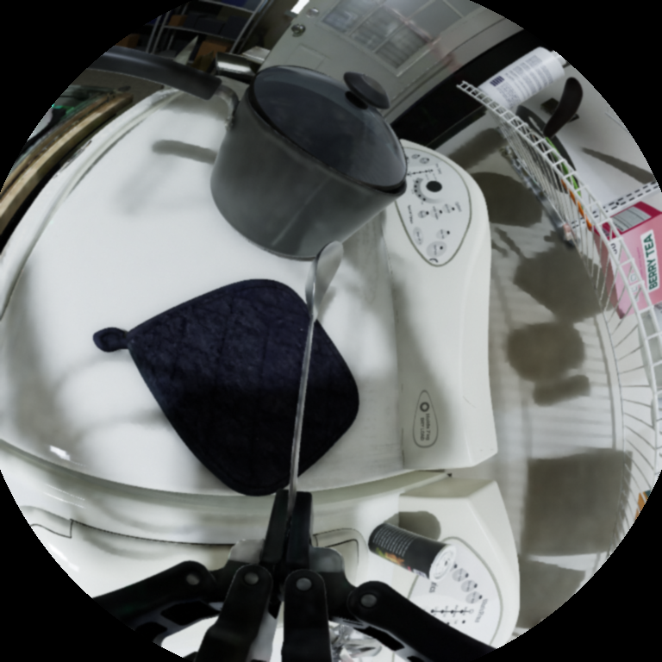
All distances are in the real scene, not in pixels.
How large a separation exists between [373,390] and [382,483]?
0.15m

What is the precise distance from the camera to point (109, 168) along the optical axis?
14.6 cm

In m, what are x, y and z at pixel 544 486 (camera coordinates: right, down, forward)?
(0.454, 0.331, 0.309)

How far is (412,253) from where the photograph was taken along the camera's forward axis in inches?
13.50

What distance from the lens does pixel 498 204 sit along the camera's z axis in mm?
520

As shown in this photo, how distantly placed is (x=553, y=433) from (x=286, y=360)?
0.55 meters

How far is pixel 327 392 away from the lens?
21.8 centimetres

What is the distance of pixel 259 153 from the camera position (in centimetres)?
14.1

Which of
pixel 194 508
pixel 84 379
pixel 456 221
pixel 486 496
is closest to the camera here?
pixel 84 379

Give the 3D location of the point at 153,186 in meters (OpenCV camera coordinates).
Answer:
(-0.181, -0.147, 0.176)

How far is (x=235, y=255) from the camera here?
21.5cm

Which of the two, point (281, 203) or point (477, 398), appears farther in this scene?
point (477, 398)

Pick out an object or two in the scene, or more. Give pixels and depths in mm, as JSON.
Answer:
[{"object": "spoon", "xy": [321, 271], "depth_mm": 152}, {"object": "dark grey pot", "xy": [271, 170], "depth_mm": 149}, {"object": "small black can", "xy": [406, 556], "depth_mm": 154}]

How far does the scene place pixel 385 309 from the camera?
1.054 feet

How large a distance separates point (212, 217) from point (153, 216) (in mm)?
61

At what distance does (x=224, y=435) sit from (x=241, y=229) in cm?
17.7

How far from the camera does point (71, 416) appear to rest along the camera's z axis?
9.6 cm

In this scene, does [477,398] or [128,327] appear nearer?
[128,327]
